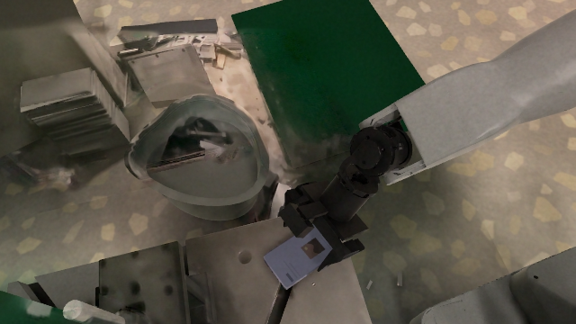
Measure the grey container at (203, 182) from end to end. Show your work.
True size: about 39.2 cm
Edges: (171, 202), (240, 105)
Apparent size = sqrt((240 - 171)^2 + (202 - 105)^2) = 119 px
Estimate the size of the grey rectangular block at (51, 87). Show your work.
True size: about 25.4 cm
Edges: (20, 94), (90, 79)
Apparent size = sqrt((90 - 20)^2 + (94 - 79)^2) = 72 px
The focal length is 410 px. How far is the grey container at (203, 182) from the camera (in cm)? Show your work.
Distance = focal length * true size / apparent size = 410 * 39.2 / 119 = 135.1 cm
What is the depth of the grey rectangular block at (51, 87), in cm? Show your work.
Distance = focal length * true size / apparent size = 410 * 25.4 / 72 = 144.6 cm
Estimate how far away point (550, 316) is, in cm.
99.9
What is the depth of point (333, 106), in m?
1.785
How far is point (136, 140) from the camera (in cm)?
133.5
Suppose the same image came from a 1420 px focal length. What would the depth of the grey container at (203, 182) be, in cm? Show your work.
Distance = focal length * true size / apparent size = 1420 * 39.2 / 119 = 467.8 cm
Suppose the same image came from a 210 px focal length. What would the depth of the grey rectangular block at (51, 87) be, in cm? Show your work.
Distance = focal length * true size / apparent size = 210 * 25.4 / 72 = 74.1 cm
